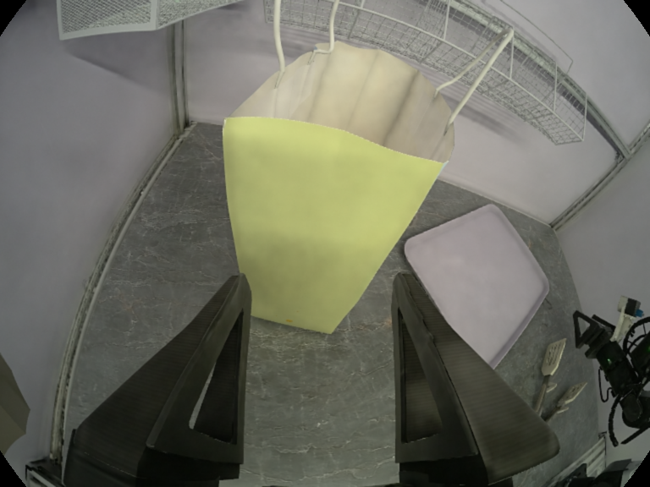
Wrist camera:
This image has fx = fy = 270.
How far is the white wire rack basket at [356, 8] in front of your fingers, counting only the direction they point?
28.2 centimeters along the approach axis.
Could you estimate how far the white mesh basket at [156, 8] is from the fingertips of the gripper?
Close to 25.0 centimeters.
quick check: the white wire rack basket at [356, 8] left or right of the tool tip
The white wire rack basket at [356, 8]? right.
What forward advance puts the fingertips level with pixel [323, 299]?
8.1 centimeters from the fingertips.
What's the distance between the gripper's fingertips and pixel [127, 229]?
Roughly 40.1 centimeters.
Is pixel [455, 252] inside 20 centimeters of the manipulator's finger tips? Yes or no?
no
